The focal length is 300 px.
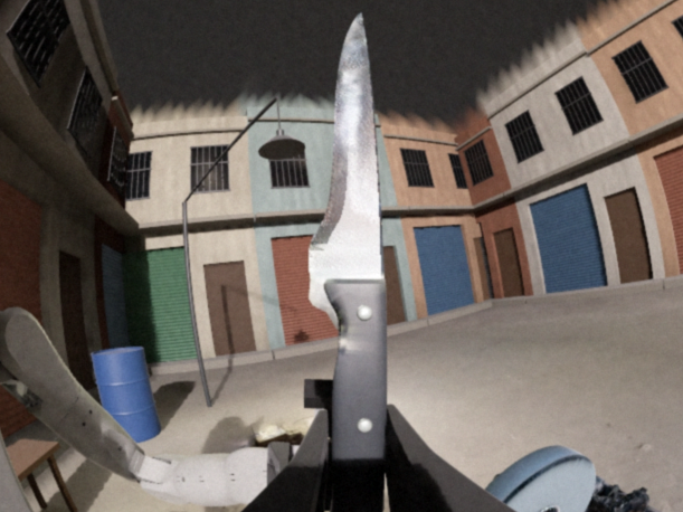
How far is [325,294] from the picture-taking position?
10.8cm

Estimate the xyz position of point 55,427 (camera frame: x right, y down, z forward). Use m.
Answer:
(-0.489, 0.295, 0.291)

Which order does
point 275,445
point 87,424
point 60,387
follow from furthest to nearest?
point 87,424
point 60,387
point 275,445

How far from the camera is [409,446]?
7.0 centimetres

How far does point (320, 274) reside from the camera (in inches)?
4.34

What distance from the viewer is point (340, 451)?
9.0cm

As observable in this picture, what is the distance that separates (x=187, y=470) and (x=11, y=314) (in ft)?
1.300

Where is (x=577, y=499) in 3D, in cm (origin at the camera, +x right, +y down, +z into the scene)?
(17.9, 18.3, 12.5)

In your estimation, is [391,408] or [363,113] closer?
[391,408]

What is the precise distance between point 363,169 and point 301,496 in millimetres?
115

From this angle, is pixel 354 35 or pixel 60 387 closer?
pixel 354 35

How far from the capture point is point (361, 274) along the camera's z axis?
4.34 inches

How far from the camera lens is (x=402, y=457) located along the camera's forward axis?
0.069m

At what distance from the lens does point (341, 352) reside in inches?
3.90

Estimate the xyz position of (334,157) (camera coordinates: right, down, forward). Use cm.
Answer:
(-0.3, -4.2, 12.5)

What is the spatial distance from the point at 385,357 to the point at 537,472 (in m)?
0.152

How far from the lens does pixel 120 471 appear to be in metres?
0.377

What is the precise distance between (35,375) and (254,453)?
376mm

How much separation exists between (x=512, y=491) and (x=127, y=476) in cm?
67.7

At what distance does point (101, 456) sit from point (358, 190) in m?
0.643

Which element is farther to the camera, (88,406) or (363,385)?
(88,406)

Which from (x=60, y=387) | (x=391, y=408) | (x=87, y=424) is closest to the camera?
(x=391, y=408)

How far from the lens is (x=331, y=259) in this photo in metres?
0.112
